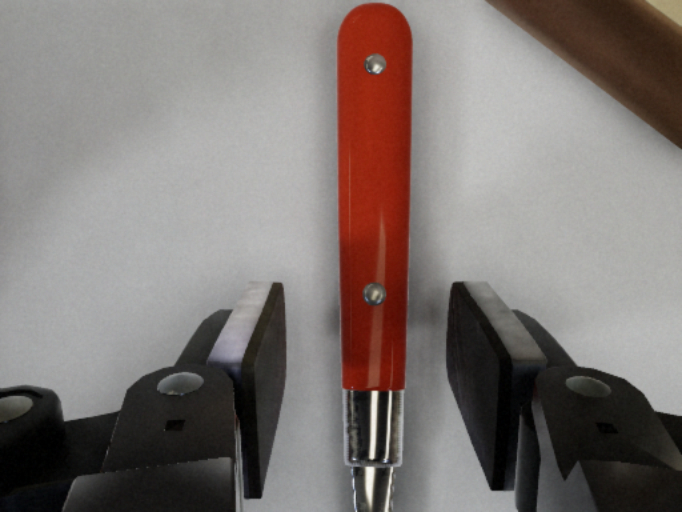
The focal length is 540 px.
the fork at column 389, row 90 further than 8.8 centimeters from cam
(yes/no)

Yes.

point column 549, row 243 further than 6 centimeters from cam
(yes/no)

Yes.

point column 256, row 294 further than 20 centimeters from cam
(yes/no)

No.

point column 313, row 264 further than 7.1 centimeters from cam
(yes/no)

Yes.

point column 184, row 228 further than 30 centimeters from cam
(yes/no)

No.

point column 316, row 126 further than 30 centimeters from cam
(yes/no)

No.

